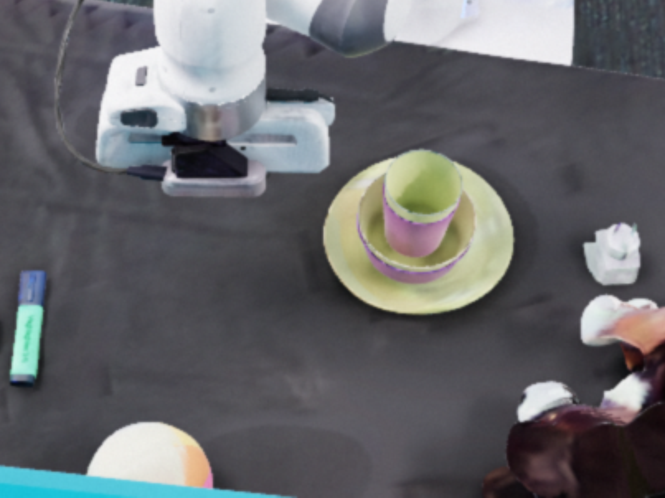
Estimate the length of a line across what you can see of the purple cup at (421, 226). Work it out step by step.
True span ~ 6.2 cm
Opposite edges: (384, 217), (445, 233)
Span in pixels = sqrt((445 - 384)**2 + (233 - 217)**2) = 63 px
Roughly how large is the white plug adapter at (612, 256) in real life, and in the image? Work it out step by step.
True span ~ 5.9 cm
Opposite edges: (610, 226), (614, 283)
Span in pixels = sqrt((614 - 610)**2 + (283 - 226)**2) = 57 px
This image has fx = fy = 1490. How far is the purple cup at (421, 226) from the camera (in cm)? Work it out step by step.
Distance from the camera = focal length * true span / span in pixels = 1490 * 6.2 / 63 = 146.6 cm
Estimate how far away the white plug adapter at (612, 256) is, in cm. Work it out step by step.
Distance from the camera = focal length * true span / span in pixels = 1490 * 5.9 / 57 = 154.2 cm
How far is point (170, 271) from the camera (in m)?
1.479
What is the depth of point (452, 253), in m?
1.506
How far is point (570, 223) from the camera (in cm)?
156.3
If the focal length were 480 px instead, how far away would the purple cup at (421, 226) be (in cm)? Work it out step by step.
Distance from the camera = focal length * true span / span in pixels = 480 * 6.2 / 63 = 47.2 cm
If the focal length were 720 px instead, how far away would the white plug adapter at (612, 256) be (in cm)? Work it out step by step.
Distance from the camera = focal length * true span / span in pixels = 720 * 5.9 / 57 = 74.5 cm
